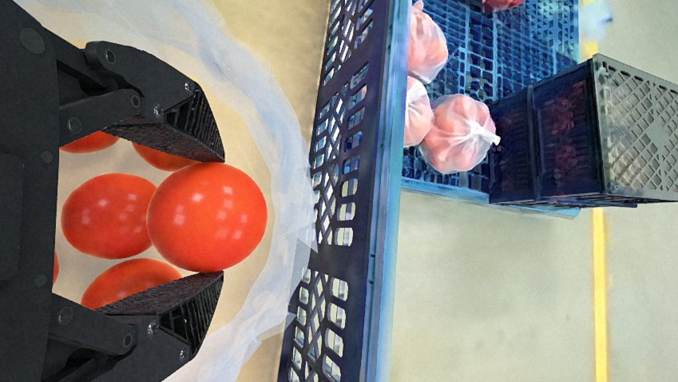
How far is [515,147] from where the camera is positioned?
3.162ft

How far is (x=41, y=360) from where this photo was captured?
0.07 meters

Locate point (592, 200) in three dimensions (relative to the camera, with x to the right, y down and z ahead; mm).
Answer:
(780, 30, 969)

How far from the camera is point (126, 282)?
22.5 cm

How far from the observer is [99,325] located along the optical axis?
0.10 m

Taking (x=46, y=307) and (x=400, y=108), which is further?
(x=400, y=108)

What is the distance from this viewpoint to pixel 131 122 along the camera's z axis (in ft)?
0.41

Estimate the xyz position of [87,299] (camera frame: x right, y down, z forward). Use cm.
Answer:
(-15.7, 6.8, 22.2)

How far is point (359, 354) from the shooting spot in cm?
19.1

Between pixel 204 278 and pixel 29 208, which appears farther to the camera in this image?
pixel 204 278

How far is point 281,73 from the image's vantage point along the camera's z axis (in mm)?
340

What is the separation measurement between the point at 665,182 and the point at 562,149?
0.29 meters

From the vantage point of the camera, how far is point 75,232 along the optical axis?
0.22 metres

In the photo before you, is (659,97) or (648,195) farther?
(659,97)

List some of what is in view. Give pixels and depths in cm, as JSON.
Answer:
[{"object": "red tomato", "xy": [217, 200], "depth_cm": 16.4}, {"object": "dark crate", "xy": [592, 184], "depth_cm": 75.3}, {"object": "blue crate", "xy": [369, 280], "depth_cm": 20.8}]

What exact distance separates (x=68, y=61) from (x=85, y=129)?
1.9 cm

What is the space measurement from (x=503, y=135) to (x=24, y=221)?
1131 mm

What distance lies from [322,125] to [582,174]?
0.76m
